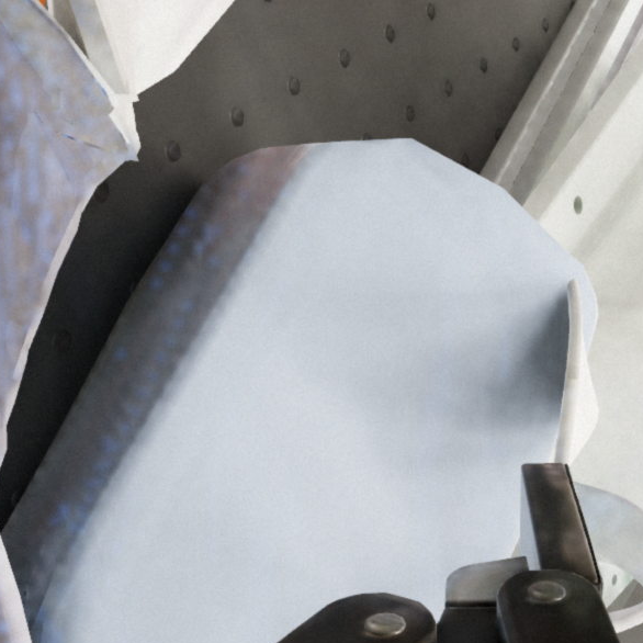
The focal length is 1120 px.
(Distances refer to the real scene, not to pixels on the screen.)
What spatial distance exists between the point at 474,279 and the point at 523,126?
0.195m

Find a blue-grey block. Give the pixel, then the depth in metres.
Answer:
(335, 444), 0.205 metres

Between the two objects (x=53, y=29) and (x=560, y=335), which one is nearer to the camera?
(x=53, y=29)

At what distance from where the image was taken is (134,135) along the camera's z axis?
11.7 centimetres

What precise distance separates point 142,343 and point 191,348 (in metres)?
0.034

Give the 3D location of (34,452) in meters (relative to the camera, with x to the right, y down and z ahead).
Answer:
(-0.063, 0.029, 0.253)

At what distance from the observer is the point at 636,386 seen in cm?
31.4

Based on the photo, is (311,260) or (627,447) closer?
(311,260)

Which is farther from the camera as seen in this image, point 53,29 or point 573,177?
point 573,177

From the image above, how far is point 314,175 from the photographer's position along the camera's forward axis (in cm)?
21.2

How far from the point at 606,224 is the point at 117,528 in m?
0.220

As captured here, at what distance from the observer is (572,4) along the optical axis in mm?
450

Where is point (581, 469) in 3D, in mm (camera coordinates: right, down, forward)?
(79, 45, 333)

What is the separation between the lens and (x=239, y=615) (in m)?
0.191

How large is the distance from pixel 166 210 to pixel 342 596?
0.120 metres

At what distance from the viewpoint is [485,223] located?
22.8 cm

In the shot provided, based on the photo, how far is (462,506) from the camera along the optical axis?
21.5 centimetres

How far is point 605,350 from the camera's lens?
31.7 cm
